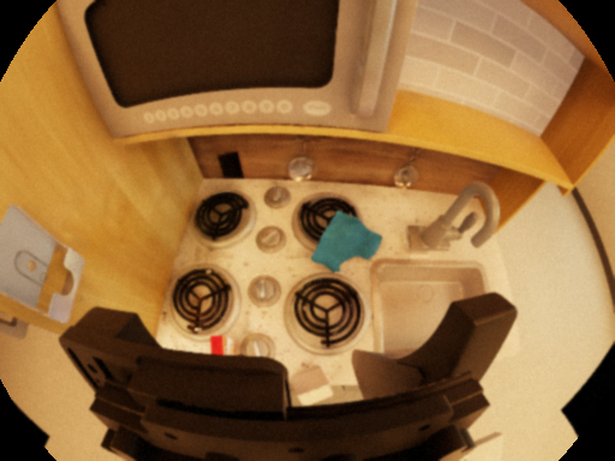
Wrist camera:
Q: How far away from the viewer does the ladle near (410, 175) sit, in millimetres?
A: Roughly 439 mm
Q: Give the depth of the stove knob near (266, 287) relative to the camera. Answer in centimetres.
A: Roughly 35.5 cm
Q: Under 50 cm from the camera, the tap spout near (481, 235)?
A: Yes
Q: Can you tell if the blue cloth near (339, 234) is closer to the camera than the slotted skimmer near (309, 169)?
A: Yes
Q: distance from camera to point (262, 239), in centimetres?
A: Roughly 39.5 cm
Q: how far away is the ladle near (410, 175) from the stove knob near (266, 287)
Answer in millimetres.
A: Roughly 349 mm
